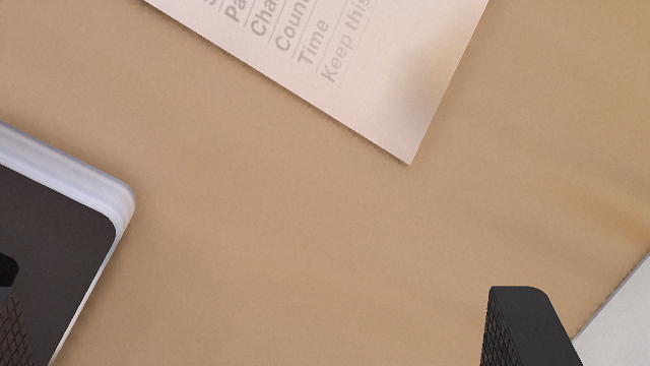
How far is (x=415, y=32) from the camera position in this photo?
16.1 cm

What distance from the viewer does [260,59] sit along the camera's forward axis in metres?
0.163

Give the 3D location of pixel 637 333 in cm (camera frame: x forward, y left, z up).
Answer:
(19.9, -9.3, -4.5)

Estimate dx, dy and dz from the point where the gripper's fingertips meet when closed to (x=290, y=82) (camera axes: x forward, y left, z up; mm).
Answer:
(65, -2, 49)

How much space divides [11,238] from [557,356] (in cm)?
13.4

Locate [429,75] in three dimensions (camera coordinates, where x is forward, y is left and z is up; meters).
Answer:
(0.165, -0.026, 0.026)

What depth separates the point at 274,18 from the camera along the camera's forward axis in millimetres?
159

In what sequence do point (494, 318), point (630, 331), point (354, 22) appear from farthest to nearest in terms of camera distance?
point (630, 331) > point (354, 22) > point (494, 318)

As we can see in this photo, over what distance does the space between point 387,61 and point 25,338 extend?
0.334 feet

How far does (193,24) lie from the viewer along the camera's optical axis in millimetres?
160

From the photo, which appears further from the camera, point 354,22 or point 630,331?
point 630,331

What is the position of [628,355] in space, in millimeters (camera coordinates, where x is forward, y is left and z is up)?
(203, -91, -52)

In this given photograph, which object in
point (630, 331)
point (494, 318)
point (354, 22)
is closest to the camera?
point (494, 318)

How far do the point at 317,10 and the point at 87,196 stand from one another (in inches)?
2.80

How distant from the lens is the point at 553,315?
0.092m

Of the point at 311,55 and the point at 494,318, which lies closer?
the point at 494,318

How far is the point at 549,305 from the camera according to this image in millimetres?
94

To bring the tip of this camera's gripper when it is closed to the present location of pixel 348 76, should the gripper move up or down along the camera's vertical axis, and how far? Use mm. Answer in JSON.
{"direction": "up", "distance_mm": 50}

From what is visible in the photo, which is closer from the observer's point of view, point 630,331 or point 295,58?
point 295,58

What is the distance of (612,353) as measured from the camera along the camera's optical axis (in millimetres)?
202

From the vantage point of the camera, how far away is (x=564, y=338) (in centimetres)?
8.8

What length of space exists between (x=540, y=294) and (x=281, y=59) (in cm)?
9.1

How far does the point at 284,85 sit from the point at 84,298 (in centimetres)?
7.5

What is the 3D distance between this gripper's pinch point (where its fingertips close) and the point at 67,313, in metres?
0.094

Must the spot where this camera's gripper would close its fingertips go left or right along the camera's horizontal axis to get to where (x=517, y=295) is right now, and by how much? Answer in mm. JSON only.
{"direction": "right", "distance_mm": 38}

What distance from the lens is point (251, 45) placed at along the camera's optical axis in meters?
0.162

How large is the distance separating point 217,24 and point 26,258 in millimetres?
75
